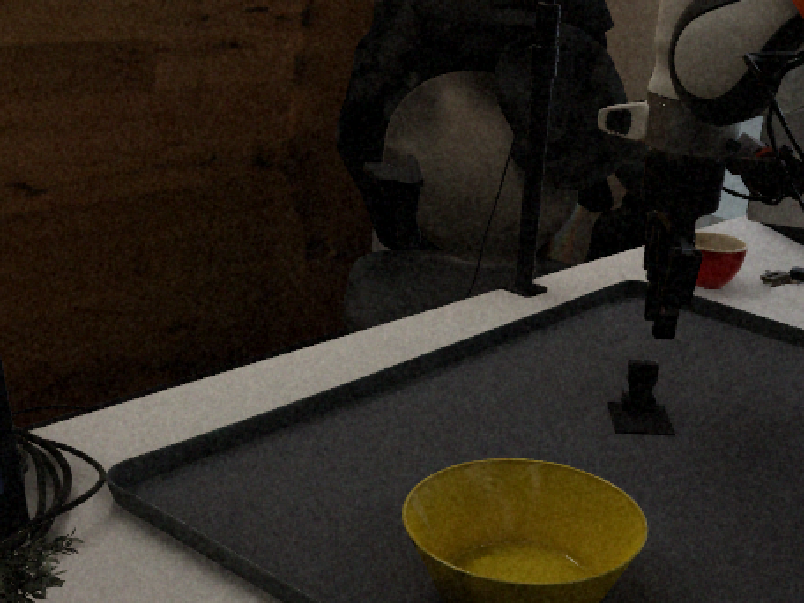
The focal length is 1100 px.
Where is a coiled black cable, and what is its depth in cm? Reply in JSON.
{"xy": [59, 505], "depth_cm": 85.7}
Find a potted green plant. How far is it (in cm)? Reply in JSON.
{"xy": [4, 573], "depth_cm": 60.9}
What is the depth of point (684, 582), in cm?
85.5
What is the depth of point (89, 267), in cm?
250.8
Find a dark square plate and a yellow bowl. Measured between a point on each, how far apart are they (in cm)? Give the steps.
Dark square plate: at (637, 408), depth ≈ 113.2 cm
Yellow bowl: at (566, 558), depth ≈ 86.4 cm
Gap in the image plane ≈ 14.5 cm
Depth gap = 113.2 - 86.4 = 26.8 cm
Distance = sqrt(gap in the image plane^2 + depth gap^2) = sqrt(14.5^2 + 26.8^2) = 30.5 cm
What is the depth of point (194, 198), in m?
2.674
